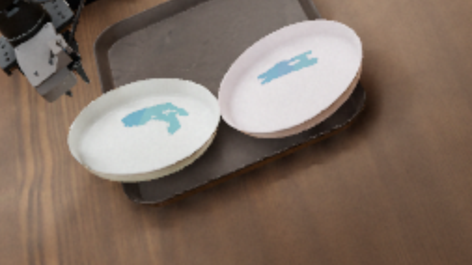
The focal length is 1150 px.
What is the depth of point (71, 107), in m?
1.523
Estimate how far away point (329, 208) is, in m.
1.197
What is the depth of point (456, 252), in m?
1.088
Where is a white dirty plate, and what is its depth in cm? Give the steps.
Pixel: (176, 112)
Opposite edges: (71, 129), (216, 129)
Span in pixels = 216 - 71 = 145 px
True span: about 17.7 cm
Depth = focal length * true span / span in pixels = 1150 * 17.7 / 145 = 140.4 cm
